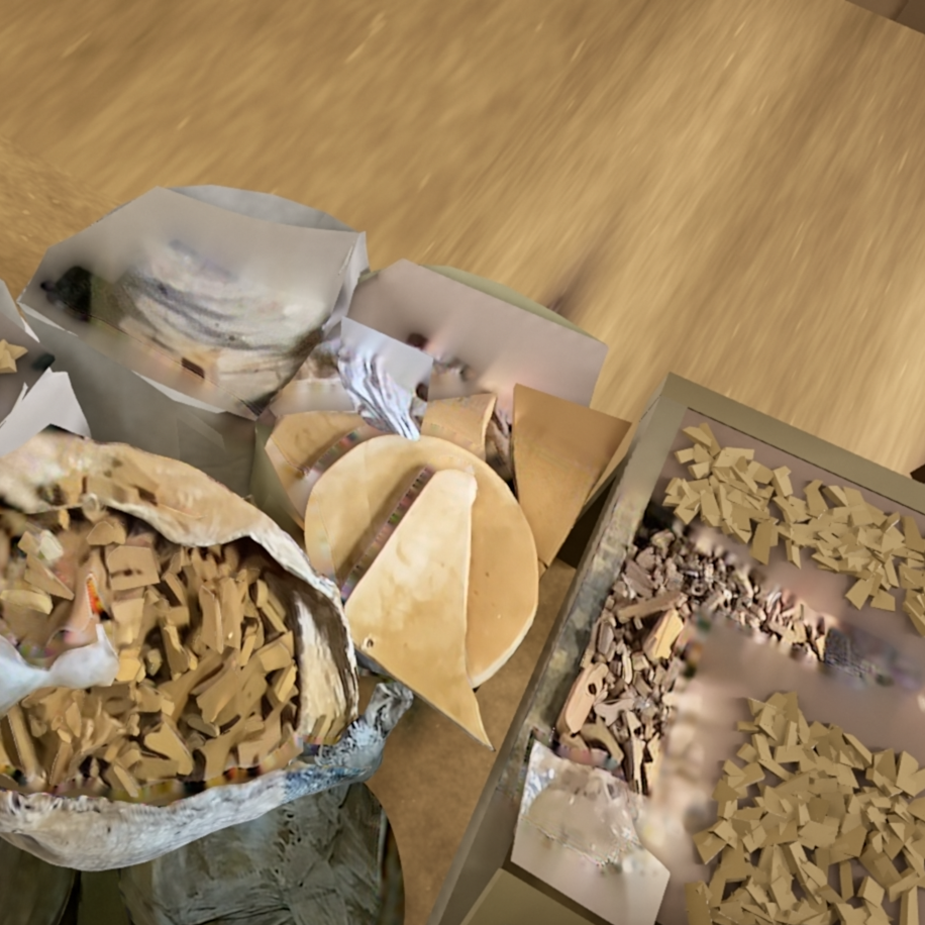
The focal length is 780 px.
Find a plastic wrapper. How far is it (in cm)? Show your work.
Location: (559, 825)
Edges: (560, 891), (622, 790)
Size in the image = √((622 - 560)² + (891 - 790)²) = 119 px
Real size ≈ 9.2 cm
Distance from the camera = focal length · real size / size in the image = 780 · 9.2 / 119 = 60.3 cm
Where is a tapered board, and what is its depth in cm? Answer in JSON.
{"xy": [561, 436], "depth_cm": 78.0}
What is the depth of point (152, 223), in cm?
76.5
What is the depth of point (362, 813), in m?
0.713
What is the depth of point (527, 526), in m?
0.723
